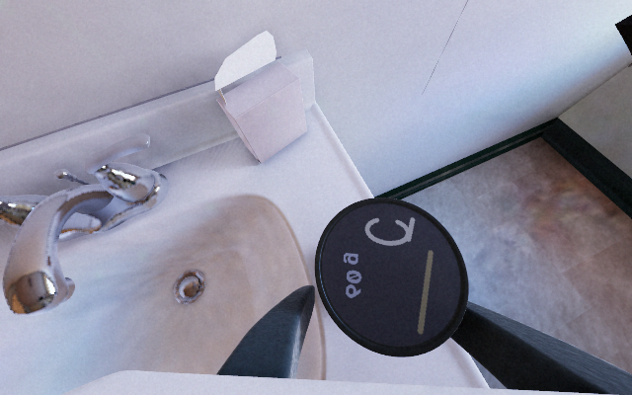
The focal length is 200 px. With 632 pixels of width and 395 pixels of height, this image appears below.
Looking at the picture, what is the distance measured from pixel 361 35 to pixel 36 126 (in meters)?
0.40

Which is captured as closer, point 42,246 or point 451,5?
point 42,246

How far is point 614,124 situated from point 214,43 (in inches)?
69.06

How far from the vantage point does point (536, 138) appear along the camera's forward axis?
119.6 cm

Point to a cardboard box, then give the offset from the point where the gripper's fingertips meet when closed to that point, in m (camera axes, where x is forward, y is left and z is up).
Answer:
[261,106], offset (0.056, 0.096, 0.170)

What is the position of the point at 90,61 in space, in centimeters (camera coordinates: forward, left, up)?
(18.6, 21.4, 12.9)

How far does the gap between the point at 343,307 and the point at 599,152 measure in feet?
5.84

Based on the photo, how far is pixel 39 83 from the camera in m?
0.18

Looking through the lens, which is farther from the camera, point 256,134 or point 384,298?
point 256,134

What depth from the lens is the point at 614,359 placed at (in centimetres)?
78.4

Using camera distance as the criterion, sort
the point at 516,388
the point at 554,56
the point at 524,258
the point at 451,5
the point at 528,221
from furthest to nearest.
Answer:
the point at 528,221
the point at 524,258
the point at 554,56
the point at 451,5
the point at 516,388

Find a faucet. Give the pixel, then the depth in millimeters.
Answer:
(33, 250), 165 millimeters

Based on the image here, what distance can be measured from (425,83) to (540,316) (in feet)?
3.75

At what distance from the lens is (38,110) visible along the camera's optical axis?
200mm

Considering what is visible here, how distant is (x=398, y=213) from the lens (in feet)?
0.36

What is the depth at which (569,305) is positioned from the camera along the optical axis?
33.88 inches

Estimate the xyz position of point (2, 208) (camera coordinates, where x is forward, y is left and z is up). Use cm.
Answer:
(19.7, 31.5, -1.1)

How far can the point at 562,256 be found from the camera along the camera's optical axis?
0.94m

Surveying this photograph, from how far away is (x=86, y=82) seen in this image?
19.7 centimetres
